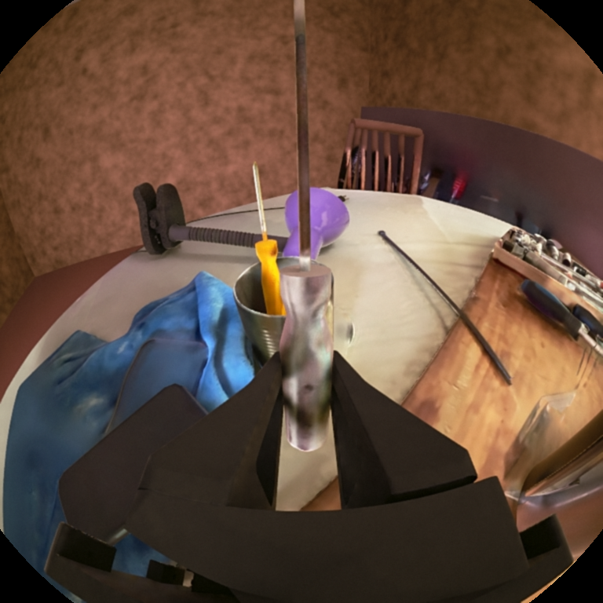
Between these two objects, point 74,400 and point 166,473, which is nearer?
point 166,473

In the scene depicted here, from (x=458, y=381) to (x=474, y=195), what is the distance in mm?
1151

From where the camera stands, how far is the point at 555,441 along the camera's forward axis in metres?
0.129

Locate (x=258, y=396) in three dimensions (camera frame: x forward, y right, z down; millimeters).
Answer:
(68, -12, 26)

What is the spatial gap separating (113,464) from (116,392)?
0.252 ft

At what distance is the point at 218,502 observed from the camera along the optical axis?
3.2 centimetres

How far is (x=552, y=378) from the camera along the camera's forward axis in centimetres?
18.1

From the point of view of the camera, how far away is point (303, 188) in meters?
0.078

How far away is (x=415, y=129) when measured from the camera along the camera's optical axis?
758mm

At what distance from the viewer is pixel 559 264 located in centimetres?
36.2

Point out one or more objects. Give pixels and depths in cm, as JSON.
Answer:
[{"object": "yellow screwdriver", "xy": [265, 246], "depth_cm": 20.3}, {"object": "black cable tie", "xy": [436, 286], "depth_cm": 30.8}, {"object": "blue black screwdriver", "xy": [559, 312], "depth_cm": 23.2}, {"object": "purple desk lamp", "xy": [161, 206], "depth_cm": 35.4}, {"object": "grey screwdriver", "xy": [308, 401], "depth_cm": 9.8}, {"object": "wooden chair", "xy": [360, 127], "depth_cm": 71.6}]

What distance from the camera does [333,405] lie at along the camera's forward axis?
0.319 ft

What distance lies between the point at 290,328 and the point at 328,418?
5.0 centimetres

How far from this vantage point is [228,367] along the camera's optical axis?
0.189 metres

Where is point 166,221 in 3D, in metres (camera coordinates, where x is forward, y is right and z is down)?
(0.367, -0.217, -0.129)

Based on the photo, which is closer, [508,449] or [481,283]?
[508,449]

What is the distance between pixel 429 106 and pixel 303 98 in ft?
6.428

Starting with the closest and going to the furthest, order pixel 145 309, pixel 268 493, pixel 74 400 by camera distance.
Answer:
pixel 268 493 < pixel 74 400 < pixel 145 309
